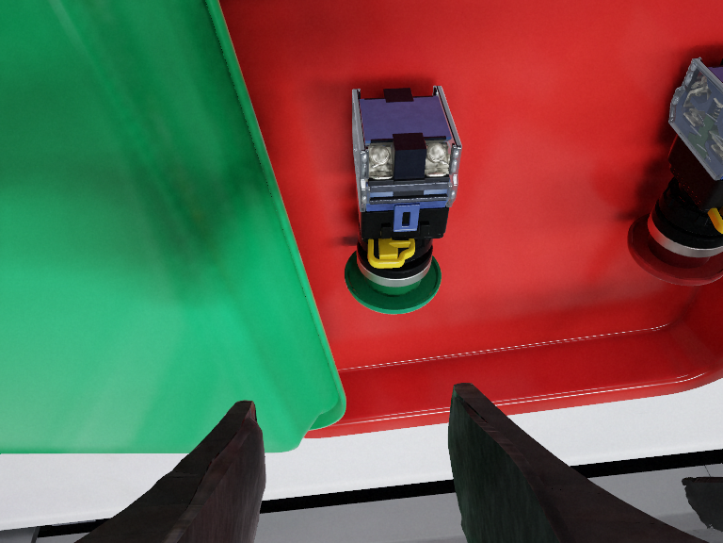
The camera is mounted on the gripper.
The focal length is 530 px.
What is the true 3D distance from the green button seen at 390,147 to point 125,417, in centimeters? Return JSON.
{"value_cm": 15.2}
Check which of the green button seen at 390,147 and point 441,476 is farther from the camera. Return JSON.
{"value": "point 441,476"}
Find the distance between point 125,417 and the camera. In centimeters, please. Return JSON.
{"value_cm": 21.2}
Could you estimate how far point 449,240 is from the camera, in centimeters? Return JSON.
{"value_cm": 22.4}
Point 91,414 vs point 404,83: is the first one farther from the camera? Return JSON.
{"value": true}
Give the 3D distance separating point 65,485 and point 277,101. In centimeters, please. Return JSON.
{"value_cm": 36.9}
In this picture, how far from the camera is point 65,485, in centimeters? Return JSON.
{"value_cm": 39.7}
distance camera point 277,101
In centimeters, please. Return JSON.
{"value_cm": 17.0}
